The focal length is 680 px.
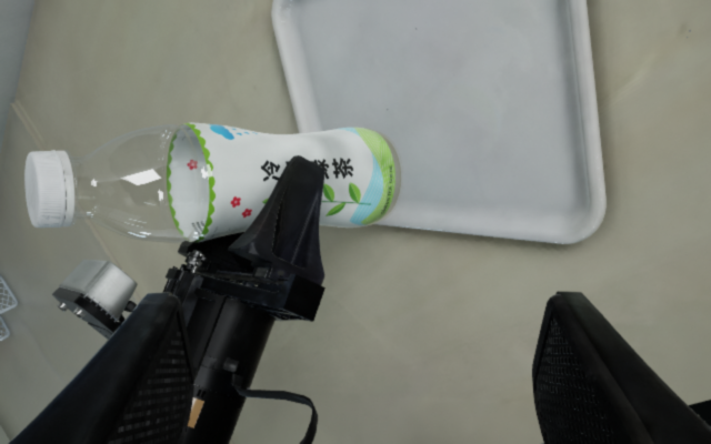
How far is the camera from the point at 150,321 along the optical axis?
10.8 cm

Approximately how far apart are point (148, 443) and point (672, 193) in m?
0.362

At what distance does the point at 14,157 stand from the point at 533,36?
923mm

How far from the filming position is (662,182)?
0.392m

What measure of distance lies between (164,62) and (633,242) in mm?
489

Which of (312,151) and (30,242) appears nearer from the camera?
(312,151)

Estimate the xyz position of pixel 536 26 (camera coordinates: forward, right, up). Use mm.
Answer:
(404, 107, 116)

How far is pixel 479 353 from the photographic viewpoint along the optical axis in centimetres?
54.6

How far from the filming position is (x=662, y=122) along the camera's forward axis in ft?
1.243

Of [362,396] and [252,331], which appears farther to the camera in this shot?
[362,396]

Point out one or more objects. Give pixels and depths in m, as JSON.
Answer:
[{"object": "white bottle cap", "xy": [41, 173], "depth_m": 0.339}]

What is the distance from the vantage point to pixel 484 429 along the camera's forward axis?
57.7 centimetres

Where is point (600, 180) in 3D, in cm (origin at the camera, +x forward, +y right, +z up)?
(40.4, 14.6, 2.5)

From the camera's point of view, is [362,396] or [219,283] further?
[362,396]

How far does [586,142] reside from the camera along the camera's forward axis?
40.1 cm

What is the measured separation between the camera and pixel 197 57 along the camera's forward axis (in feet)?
2.137

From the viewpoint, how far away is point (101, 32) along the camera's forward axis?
0.755 meters
